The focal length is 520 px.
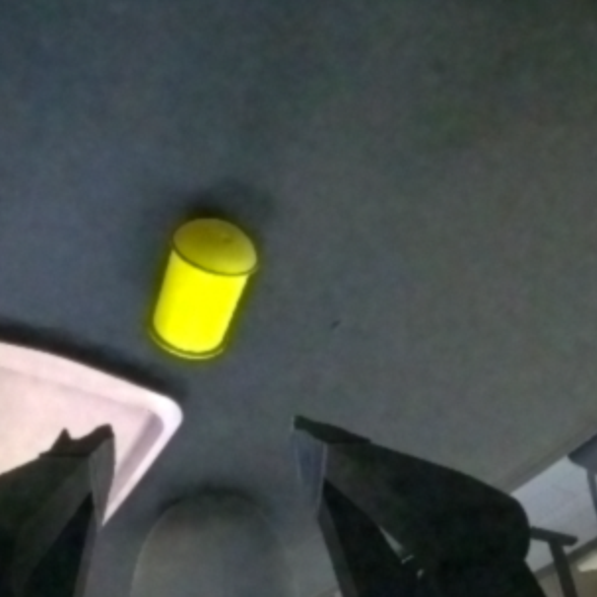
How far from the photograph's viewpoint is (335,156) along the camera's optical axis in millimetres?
192

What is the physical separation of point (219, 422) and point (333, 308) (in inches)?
3.81

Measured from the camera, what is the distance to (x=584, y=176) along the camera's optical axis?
0.694ft

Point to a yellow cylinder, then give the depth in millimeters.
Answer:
(213, 266), 175 millimeters

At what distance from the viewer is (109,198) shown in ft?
0.60

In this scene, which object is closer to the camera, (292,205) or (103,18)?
(103,18)

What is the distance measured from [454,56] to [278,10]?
0.06 metres

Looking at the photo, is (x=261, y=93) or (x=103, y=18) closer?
(x=103, y=18)

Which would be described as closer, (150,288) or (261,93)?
(261,93)

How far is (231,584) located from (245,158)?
22.7 centimetres

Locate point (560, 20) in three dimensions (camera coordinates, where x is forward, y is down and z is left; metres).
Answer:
(0.165, -0.107, -0.103)

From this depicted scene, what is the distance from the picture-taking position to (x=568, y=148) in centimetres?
20.2

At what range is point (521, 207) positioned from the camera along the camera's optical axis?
219 millimetres

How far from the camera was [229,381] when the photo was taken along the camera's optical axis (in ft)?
0.85

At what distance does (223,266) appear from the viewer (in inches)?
6.94

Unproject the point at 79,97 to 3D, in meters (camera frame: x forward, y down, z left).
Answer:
(0.158, -0.071, 0.068)

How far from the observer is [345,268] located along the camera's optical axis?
22.6 cm

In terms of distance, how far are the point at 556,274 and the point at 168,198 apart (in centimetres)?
18.9
